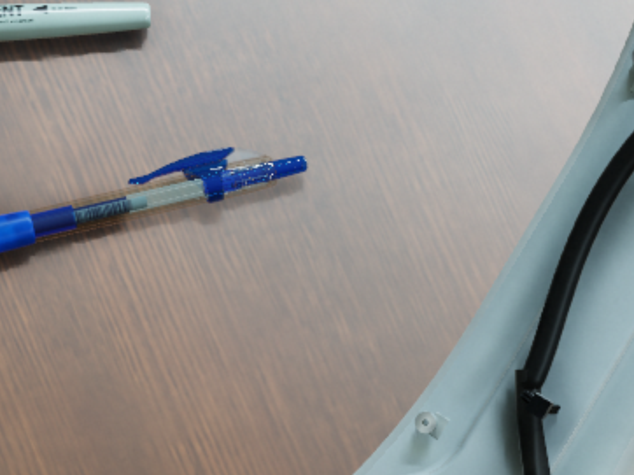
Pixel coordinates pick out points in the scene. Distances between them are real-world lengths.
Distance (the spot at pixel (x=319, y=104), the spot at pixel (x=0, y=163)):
11 centimetres
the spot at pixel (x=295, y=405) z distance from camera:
130 centimetres
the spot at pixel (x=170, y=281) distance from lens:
131 centimetres
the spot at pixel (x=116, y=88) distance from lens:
134 centimetres
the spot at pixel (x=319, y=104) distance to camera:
134 centimetres
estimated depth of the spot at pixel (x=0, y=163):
132 centimetres
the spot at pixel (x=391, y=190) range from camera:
133 centimetres
